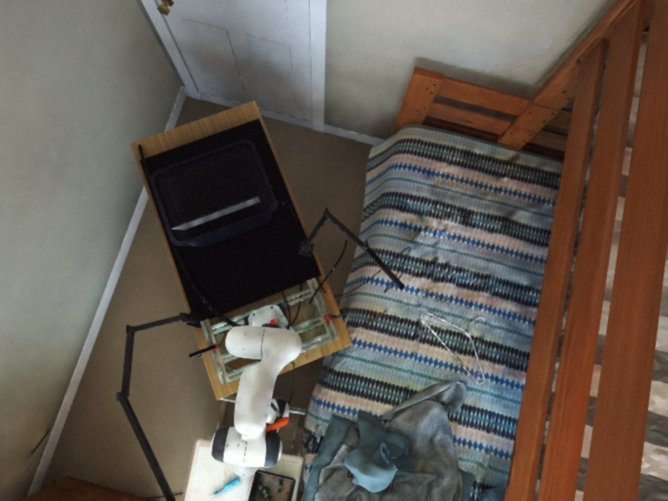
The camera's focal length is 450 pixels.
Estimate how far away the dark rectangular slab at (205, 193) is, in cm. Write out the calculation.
Physical span ≈ 31.9 cm
Edges: (174, 205), (251, 177)
Apparent span = √((251 − 174)² + (205 − 177)²) = 82 px
Depth = focal length × physical span ÷ apparent span = 450 × 31.9 ÷ 82 = 175.1 cm
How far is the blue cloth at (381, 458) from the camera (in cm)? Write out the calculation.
Physical span ≈ 24.5 cm
Edges: (372, 492), (389, 433)
Apparent span = √((389 − 372)² + (492 − 433)²) = 61 px
Depth = focal length × physical span ÷ apparent span = 450 × 24.5 ÷ 61 = 180.7 cm
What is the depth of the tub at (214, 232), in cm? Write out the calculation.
Physical span ≈ 44.3 cm
Edges: (161, 215), (267, 177)
Apparent span = √((267 − 161)² + (215 − 177)²) = 113 px
Depth = focal length × physical span ÷ apparent span = 450 × 44.3 ÷ 113 = 176.4 cm
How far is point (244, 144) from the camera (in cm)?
186.8
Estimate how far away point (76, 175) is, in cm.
212.1
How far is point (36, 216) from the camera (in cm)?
192.6
